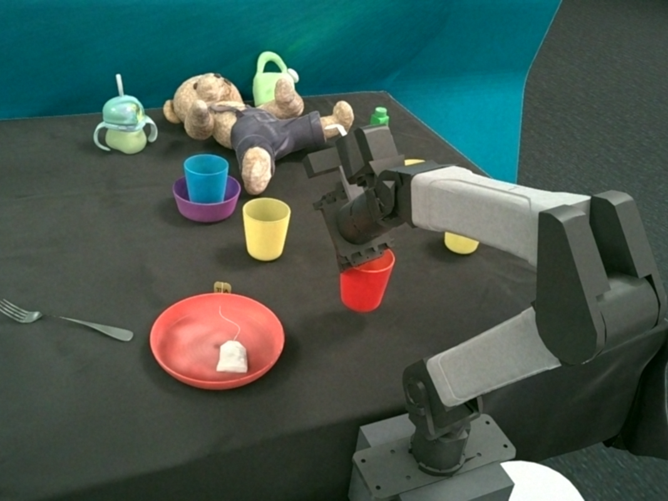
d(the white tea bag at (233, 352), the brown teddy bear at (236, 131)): 23.1 inches
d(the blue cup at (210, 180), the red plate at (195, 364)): 15.0 inches
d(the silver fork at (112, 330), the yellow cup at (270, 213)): 12.9 inches
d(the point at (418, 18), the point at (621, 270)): 51.2 inches
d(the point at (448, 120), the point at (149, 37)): 35.0 inches
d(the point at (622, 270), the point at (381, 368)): 17.7 inches
